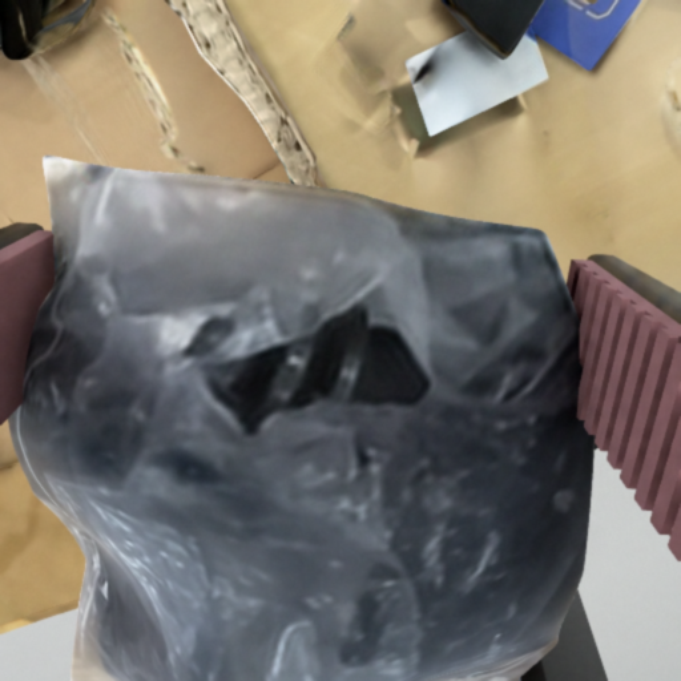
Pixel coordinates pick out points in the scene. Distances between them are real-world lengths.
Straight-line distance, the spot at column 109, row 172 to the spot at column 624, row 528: 165.4 cm.
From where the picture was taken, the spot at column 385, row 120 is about 33.8 cm away.
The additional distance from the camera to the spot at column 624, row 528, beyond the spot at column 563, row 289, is 142.4 cm.
